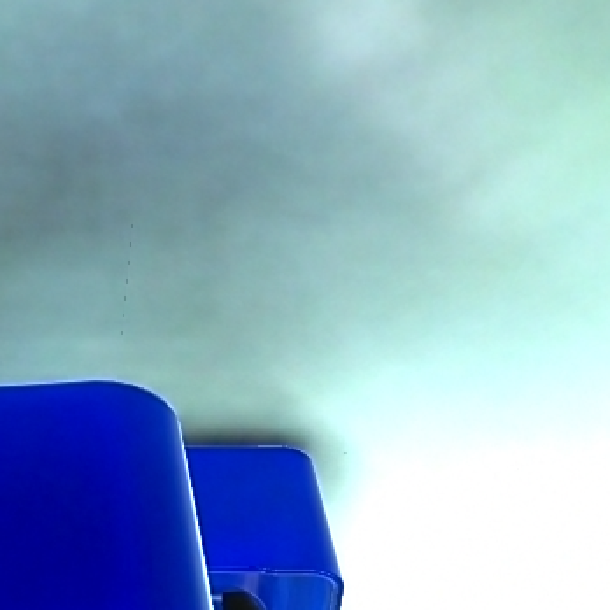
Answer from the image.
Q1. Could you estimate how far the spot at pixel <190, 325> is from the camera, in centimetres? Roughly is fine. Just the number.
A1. 18

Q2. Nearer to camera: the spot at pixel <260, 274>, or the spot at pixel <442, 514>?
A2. spot at pixel <260, 274>

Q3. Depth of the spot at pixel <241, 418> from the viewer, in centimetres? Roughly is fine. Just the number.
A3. 19

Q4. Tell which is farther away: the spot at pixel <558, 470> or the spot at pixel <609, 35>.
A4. spot at pixel <558, 470>

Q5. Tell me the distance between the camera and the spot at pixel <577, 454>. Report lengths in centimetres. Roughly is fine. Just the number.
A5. 21

